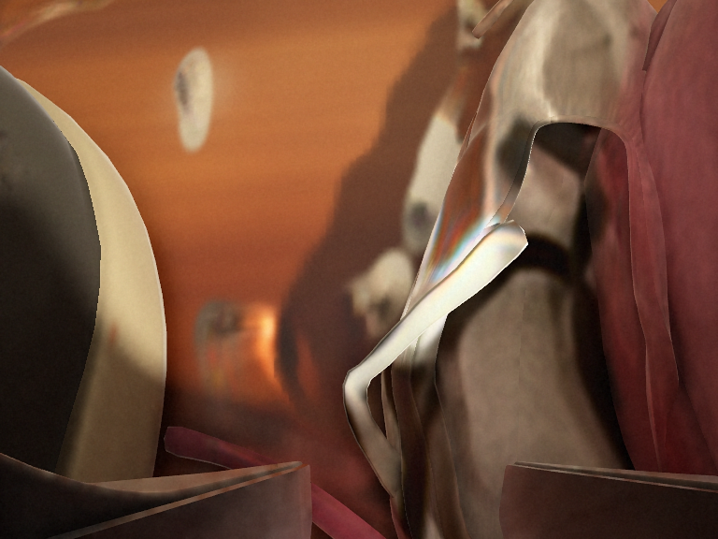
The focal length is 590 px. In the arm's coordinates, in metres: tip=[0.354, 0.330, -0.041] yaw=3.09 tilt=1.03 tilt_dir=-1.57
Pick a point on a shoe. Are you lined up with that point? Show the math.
Shoe: at (475, 352)
Spot straight below the gripper: (407, 525)
Error right in the picture ≈ 0.018 m
Error up in the picture ≈ 0.036 m
Picture right, in the arm's axes = (cos(yaw), sin(yaw)) = (cos(3.09), sin(3.09)) = (-0.999, 0.052)
Picture up, in the arm's axes = (-sin(yaw), cos(yaw)) = (-0.052, -0.999)
Move = error right × picture right + error up × picture up = 0.018 × (-0.999, 0.052) + 0.036 × (-0.052, -0.999) = (-0.020, -0.035) m
Target = tip + move = (0.354, 0.330) + (-0.020, -0.035) = (0.334, 0.295) m
Distance to move = √((-0.020)² + (-0.035)²) = 0.040 m
Lined up (within 0.02 m)? 0.040 ≥ 0.02, so no
